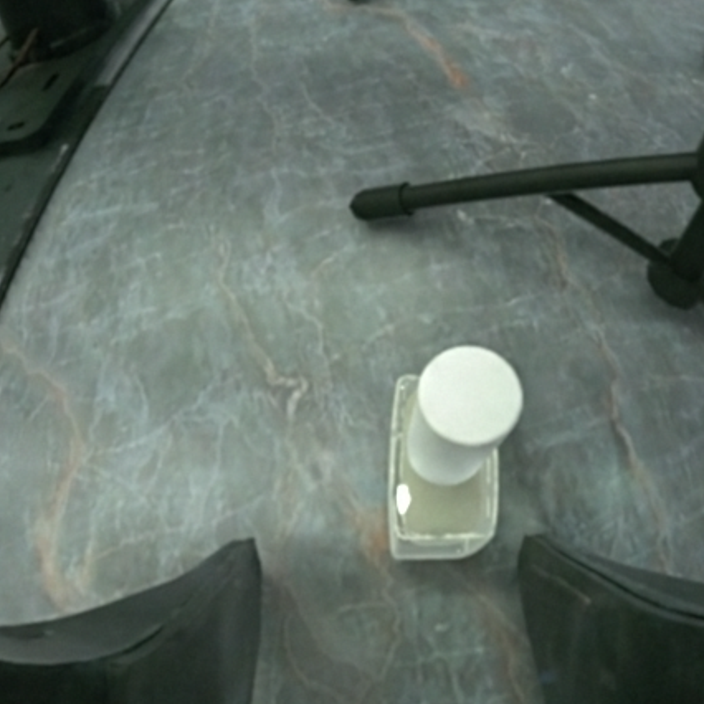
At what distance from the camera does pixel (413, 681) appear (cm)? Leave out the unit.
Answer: 11.3
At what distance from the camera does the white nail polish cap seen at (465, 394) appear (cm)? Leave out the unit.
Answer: 7.8
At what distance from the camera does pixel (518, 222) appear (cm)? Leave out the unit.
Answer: 17.8
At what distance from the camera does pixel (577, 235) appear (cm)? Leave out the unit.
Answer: 17.4
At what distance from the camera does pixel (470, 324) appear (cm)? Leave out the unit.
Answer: 15.9
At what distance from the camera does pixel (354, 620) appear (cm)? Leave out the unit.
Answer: 12.1
